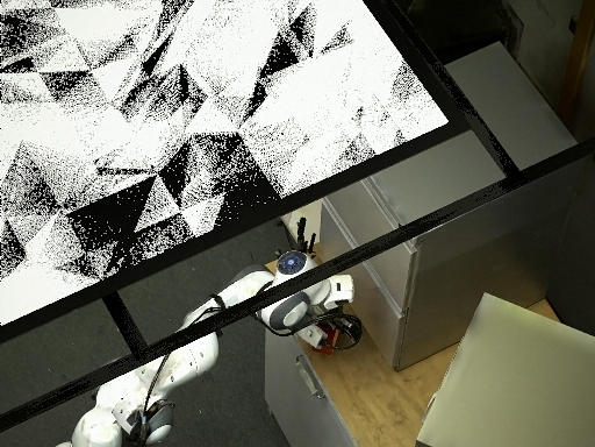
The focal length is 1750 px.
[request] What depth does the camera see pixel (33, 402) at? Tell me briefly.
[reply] I'd estimate 2.36 m.
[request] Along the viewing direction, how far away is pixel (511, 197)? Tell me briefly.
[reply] Close to 4.01 m.
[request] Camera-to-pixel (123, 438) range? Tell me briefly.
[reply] Maybe 4.57 m.
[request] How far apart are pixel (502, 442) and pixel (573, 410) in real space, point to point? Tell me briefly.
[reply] 0.17 m or so.
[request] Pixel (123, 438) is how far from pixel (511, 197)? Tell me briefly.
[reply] Looks like 1.26 m.
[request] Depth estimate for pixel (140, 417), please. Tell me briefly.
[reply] Its depth is about 3.81 m.
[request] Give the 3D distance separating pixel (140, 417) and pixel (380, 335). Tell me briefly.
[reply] Roughly 0.84 m in a straight line.
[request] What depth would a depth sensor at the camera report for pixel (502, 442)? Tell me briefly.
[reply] I'd say 3.56 m.
